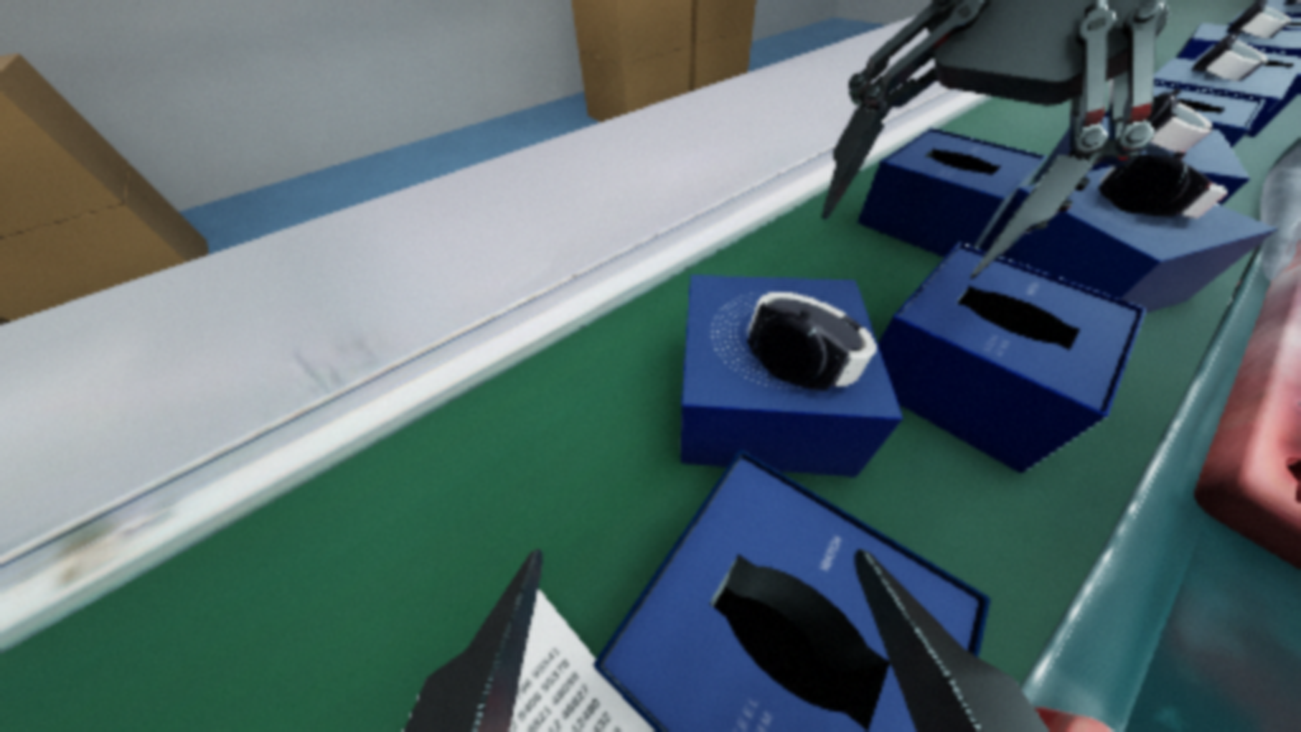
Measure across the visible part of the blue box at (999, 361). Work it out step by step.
Real span ≈ 14.5 cm
Endpoints: (969, 444), (1033, 269)
Span in pixels = √((1033 - 969)² + (444 - 269)²) = 186 px
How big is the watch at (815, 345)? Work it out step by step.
Real span ≈ 7.0 cm
Endpoints: (749, 323), (868, 363)
Span in pixels = √((868 - 749)² + (363 - 323)²) = 126 px
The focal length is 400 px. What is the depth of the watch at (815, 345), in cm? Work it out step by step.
Depth = focal length × real span / span in pixels = 400 × 7.0 / 126 = 22.2 cm
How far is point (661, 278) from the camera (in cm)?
43.5
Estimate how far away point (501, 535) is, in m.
0.272
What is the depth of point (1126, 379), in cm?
33.0
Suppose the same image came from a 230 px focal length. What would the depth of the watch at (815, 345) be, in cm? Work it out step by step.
Depth = focal length × real span / span in pixels = 230 × 7.0 / 126 = 12.8 cm
